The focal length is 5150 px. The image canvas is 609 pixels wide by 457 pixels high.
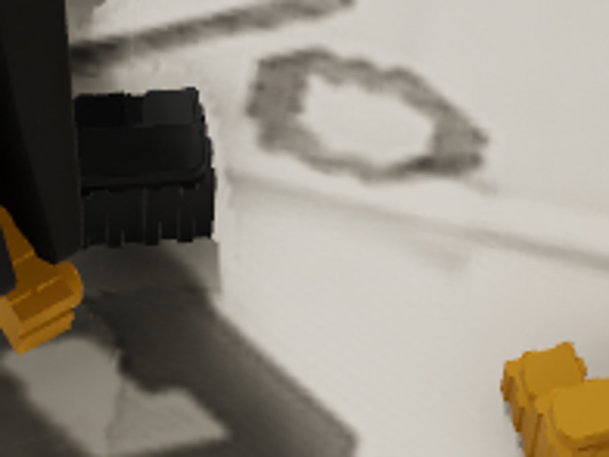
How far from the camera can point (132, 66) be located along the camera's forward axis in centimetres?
53.3

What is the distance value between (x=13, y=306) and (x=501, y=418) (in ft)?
0.210

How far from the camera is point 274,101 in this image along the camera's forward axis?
532 mm

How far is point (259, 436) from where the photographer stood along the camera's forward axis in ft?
1.685

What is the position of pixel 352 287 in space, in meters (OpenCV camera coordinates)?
(0.005, 0.006, 0.522)

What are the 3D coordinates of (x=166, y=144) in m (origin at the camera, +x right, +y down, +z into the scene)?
(-0.014, -0.008, 0.514)

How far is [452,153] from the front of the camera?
530 mm

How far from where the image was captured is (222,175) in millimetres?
528

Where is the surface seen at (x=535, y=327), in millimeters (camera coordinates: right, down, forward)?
(23, 10, 521)

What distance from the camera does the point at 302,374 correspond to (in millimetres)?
517

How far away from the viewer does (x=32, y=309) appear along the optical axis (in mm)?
473

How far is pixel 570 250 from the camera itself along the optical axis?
525mm

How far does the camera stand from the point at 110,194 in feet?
1.683

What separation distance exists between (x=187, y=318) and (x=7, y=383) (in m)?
0.020
